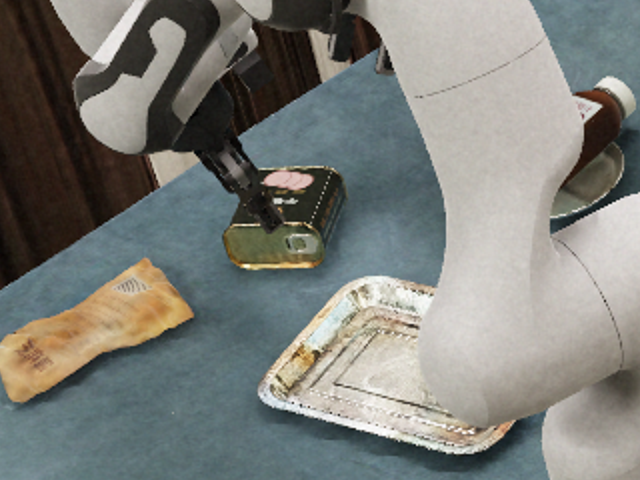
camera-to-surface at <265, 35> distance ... 367 cm
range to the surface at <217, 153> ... 284 cm
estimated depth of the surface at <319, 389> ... 287 cm
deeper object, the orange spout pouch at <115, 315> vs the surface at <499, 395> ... The orange spout pouch at <115, 315>
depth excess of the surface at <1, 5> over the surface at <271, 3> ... 98 cm
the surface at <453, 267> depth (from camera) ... 229 cm
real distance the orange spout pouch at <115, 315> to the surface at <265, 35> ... 74 cm
